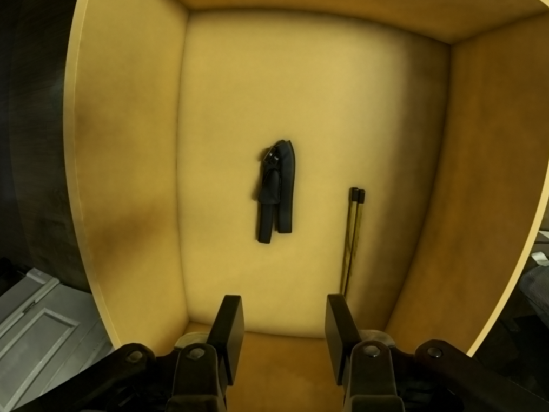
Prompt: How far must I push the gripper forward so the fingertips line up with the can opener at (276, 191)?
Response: Still 20.4 centimetres.

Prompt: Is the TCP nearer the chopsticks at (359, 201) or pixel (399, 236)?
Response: It's the chopsticks at (359, 201).

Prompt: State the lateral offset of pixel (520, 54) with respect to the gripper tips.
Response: For pixel (520, 54): 21.7 centimetres to the right.

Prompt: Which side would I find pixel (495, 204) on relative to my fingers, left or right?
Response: From what I can see, right.

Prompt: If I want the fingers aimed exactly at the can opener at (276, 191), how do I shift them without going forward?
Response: Shift 0.9 centimetres to the left and 3.3 centimetres up.

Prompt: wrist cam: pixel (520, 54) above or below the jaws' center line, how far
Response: Nudge it 17.7 centimetres up.

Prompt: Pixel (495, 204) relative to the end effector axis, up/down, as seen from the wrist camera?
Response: Offset is 3.4 centimetres up.

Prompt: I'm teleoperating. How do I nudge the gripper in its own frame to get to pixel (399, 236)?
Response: In the gripper frame, the offset from the fingertips to pixel (399, 236) is 16.5 centimetres to the right, 3.5 centimetres down and 22.9 centimetres forward.

